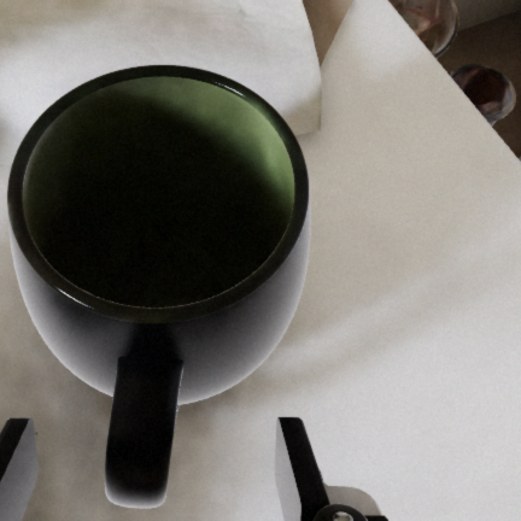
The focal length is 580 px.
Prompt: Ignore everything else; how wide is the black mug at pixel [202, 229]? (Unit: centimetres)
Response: 9.1 centimetres

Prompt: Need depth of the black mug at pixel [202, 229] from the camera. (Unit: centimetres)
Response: 26.6 centimetres

